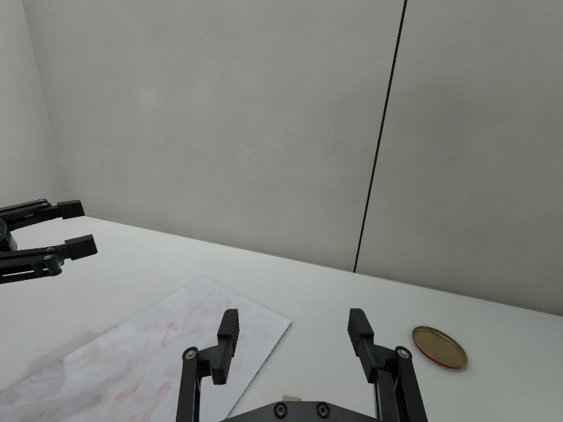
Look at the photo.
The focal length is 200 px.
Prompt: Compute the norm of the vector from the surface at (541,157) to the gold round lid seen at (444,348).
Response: ~35.7 centimeters

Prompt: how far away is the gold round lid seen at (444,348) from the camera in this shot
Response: ~30.2 centimeters

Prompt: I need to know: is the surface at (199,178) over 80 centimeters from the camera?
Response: Nope

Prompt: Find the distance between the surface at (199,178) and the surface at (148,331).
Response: ~37.1 centimeters

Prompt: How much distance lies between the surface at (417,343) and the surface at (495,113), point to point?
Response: ~40.3 centimeters

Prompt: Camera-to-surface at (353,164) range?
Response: ~43.3 centimeters

